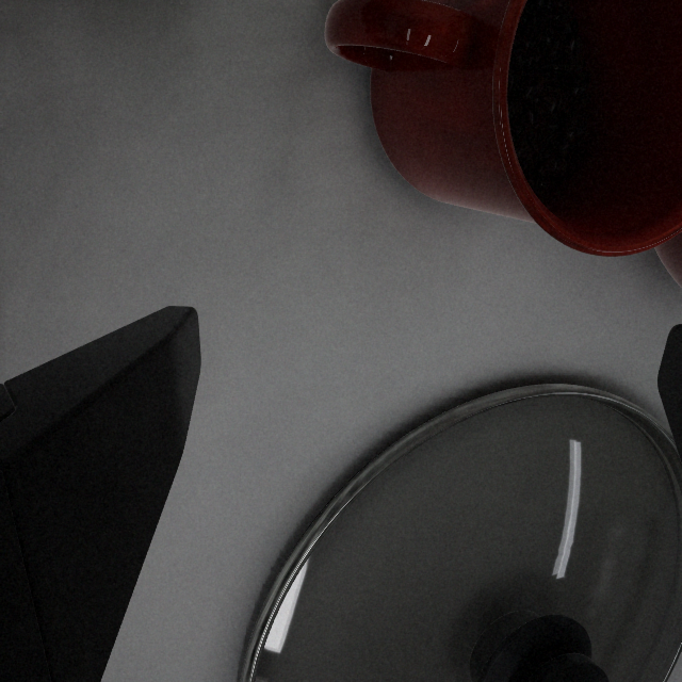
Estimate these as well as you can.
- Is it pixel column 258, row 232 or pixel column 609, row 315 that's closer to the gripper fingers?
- Pixel column 258, row 232
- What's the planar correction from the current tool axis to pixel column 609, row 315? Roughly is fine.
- Right 4 inches and down 4 inches
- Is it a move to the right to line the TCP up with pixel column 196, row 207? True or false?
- False
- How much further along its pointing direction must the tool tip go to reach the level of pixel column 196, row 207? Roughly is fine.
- 5 inches
